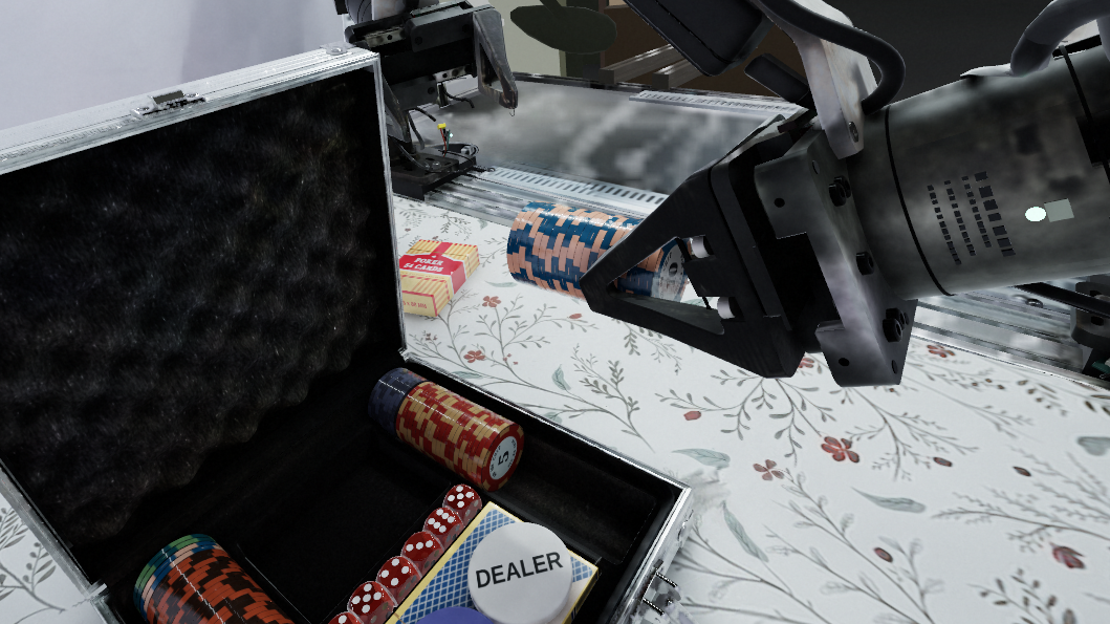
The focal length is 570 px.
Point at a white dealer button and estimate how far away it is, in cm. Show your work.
Pixel: (512, 560)
Edge pixels: (467, 576), (573, 576)
Size in pixels = 573 - 467 = 106 px
True size ≈ 4.7 cm
Depth = focal length · true size / size in pixels = 570 · 4.7 / 106 = 25.3 cm
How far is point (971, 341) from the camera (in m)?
0.41
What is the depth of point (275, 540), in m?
0.32
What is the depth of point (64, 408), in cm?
24.2
